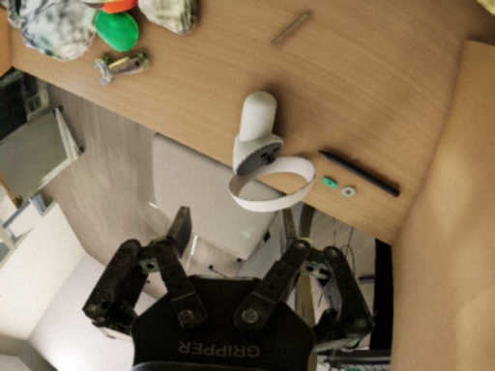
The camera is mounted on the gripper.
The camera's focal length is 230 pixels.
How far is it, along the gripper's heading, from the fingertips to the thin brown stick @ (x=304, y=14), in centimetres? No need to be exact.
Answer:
The thin brown stick @ (x=304, y=14): 10 centimetres.
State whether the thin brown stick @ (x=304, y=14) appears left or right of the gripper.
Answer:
Right, as far as I can tell.
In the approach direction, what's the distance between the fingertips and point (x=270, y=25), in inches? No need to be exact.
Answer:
I'd say 5 inches.
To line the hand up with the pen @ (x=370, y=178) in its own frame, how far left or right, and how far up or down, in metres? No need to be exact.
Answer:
You'd move 0.17 metres to the right and 0.02 metres down.
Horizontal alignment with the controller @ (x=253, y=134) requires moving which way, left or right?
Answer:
That's right.
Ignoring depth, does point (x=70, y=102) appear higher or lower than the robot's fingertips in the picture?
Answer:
In the picture, point (x=70, y=102) appears higher than the robot's fingertips.
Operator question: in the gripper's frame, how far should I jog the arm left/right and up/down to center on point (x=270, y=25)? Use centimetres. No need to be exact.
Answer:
The alignment correction needed for point (x=270, y=25) in the tool frame is 3 centimetres to the right and 15 centimetres up.
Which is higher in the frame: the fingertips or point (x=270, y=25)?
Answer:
Point (x=270, y=25) is higher in the frame.
